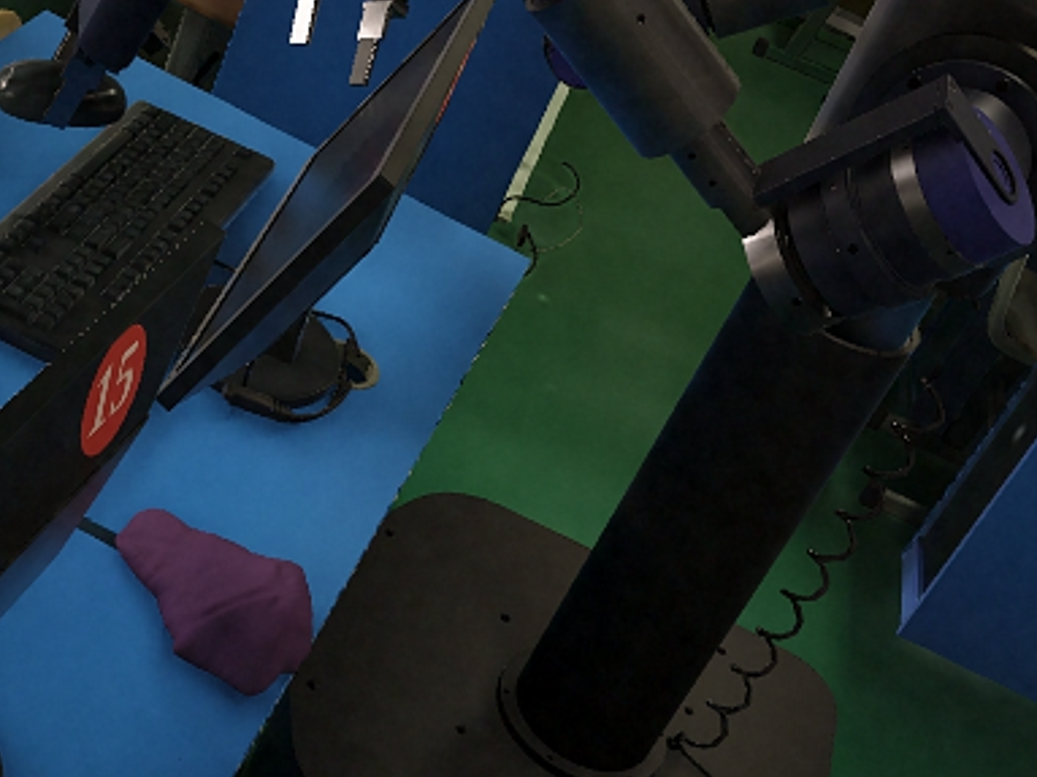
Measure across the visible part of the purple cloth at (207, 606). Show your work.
Real size ≈ 9.9 cm
Endpoints: (186, 660), (234, 541)
Size in pixels = √((234 - 186)² + (660 - 541)²) = 128 px
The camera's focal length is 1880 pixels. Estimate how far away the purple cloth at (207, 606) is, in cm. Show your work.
Distance from the camera = focal length × real size / size in pixels = 1880 × 9.9 / 128 = 145.4 cm
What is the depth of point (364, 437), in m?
1.67
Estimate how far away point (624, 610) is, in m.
1.83
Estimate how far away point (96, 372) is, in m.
1.05
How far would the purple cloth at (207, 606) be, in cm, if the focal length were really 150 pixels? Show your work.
Distance from the camera = focal length × real size / size in pixels = 150 × 9.9 / 128 = 11.6 cm
